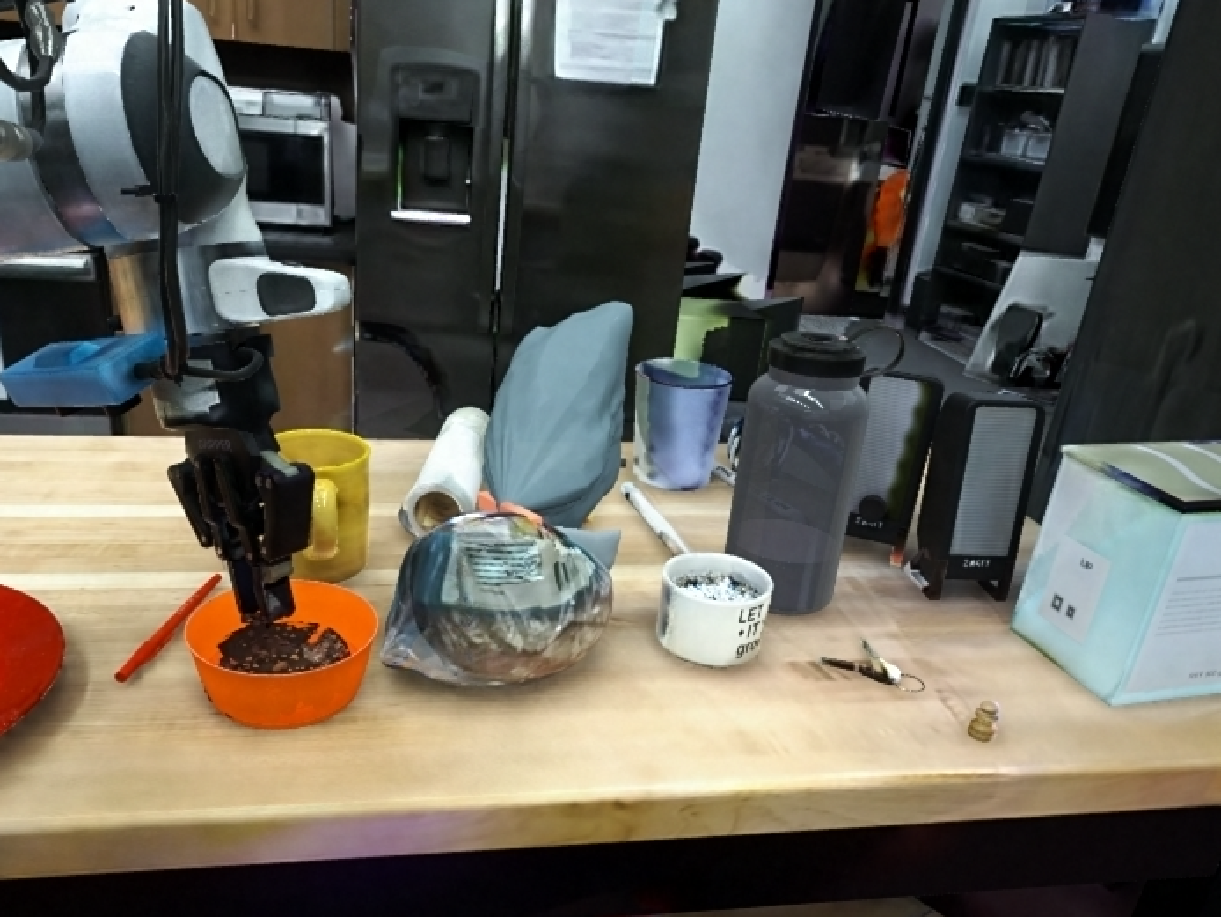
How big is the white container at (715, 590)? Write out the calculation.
Actual span: about 7.6 cm
Opposite edges: (659, 604), (766, 615)
Span in the image = sqrt((766 - 659)^2 + (615 - 604)^2) = 108 px
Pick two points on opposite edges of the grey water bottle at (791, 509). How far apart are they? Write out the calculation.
Actual span: about 18.7 cm
Opposite edges: (776, 614), (812, 377)
Span in the image = sqrt((812 - 776)^2 + (614 - 377)^2) = 240 px
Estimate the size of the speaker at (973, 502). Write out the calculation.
Actual span: about 15.5 cm
Opposite edges: (957, 579), (996, 392)
Span in the image = sqrt((996 - 957)^2 + (579 - 392)^2) = 191 px
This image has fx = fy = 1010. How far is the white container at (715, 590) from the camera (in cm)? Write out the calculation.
Distance = focal length * actual span / span in the image = 1010 * 7.6 / 108 = 71.1 cm
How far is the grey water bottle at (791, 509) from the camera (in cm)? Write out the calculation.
Distance = focal length * actual span / span in the image = 1010 * 18.7 / 240 = 78.7 cm
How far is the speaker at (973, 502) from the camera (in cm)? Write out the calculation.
Distance = focal length * actual span / span in the image = 1010 * 15.5 / 191 = 82.0 cm
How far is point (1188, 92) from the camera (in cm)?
110.6
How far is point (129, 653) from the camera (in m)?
0.689
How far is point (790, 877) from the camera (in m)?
0.666
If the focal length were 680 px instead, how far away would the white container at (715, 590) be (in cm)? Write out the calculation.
Distance = focal length * actual span / span in the image = 680 * 7.6 / 108 = 47.9 cm
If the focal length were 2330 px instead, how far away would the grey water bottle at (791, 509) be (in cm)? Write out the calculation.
Distance = focal length * actual span / span in the image = 2330 * 18.7 / 240 = 181.5 cm
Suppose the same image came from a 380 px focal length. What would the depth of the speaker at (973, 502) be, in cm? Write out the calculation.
Distance = focal length * actual span / span in the image = 380 * 15.5 / 191 = 30.8 cm
